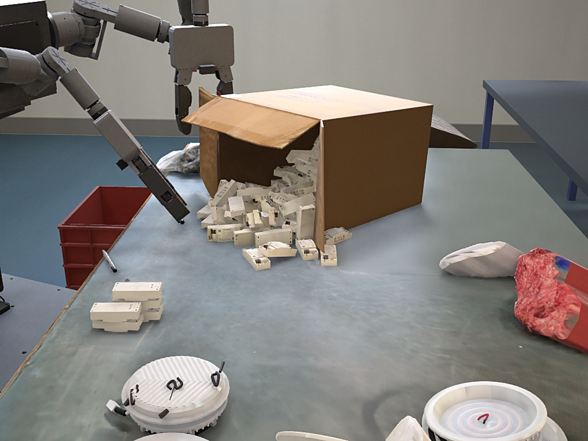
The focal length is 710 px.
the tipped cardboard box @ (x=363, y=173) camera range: 183 cm
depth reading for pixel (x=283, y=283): 158 cm
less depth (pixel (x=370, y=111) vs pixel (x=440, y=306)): pixel (x=440, y=306)
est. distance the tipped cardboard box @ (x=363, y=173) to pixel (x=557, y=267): 56 cm
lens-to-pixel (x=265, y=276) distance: 161 cm
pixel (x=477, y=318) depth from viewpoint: 143 cm
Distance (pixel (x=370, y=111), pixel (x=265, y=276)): 52 cm
